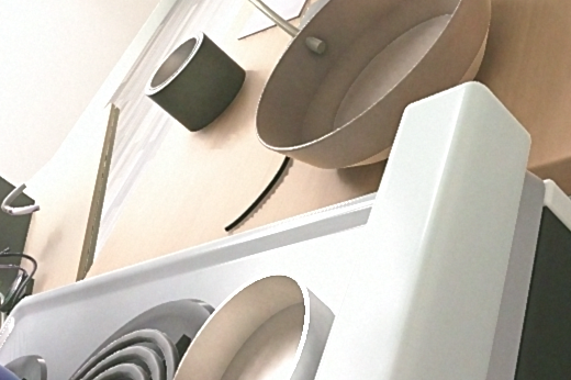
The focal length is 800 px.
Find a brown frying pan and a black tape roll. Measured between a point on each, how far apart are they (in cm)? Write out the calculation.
Brown frying pan: at (440, 24), depth ≈ 63.0 cm
Black tape roll: at (185, 91), depth ≈ 83.8 cm
Gap in the image plane ≈ 25.0 cm
Depth gap = 83.8 - 63.0 = 20.8 cm
Total distance = sqrt(gap in the image plane^2 + depth gap^2) = sqrt(25.0^2 + 20.8^2) = 32.5 cm
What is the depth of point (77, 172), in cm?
159.3
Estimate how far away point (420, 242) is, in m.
0.332
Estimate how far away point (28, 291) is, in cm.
130.5
